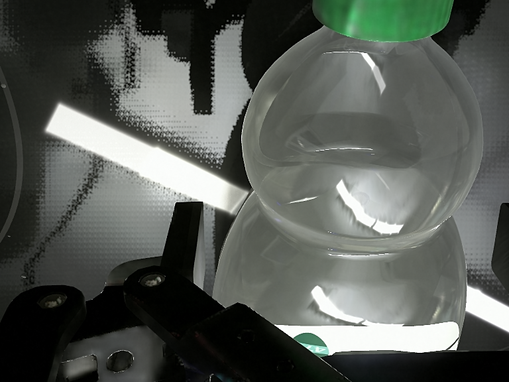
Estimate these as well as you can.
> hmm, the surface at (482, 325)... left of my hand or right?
right
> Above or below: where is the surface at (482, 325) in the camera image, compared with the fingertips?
below
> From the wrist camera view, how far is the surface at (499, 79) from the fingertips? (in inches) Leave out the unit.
2.4
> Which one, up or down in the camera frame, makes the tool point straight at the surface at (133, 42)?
up
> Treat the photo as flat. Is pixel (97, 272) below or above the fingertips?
below
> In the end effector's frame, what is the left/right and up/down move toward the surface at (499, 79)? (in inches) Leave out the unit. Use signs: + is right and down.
1.8, -1.5
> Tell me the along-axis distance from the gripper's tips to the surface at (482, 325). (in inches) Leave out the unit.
2.0
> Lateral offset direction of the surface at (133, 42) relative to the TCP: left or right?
left
